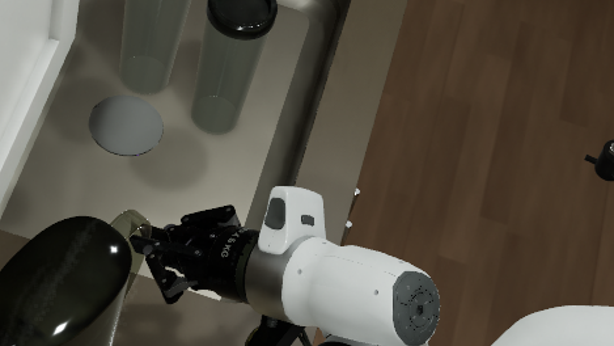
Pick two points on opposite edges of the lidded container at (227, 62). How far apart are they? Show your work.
True size ~ 8.3 cm
Edges: (200, 47), (257, 64)
Size in the image = sqrt((257 - 200)**2 + (64 - 47)**2) = 59 px
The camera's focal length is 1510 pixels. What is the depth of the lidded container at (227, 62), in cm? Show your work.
Depth = focal length * true size / size in the image = 1510 * 8.3 / 59 = 212.4 cm
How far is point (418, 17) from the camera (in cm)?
335.4
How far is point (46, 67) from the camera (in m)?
1.309
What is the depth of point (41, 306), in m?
1.459
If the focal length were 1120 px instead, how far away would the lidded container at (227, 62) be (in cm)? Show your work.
Depth = focal length * true size / size in the image = 1120 * 8.3 / 59 = 157.6 cm
